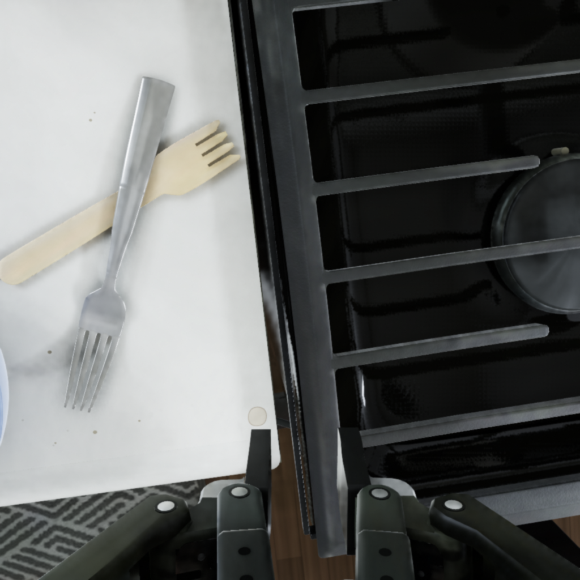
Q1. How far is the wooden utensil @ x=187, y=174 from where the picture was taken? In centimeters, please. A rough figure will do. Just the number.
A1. 38

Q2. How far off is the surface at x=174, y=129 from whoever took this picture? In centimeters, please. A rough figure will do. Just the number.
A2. 38

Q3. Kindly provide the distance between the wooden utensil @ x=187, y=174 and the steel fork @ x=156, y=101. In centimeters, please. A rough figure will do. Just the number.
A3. 5

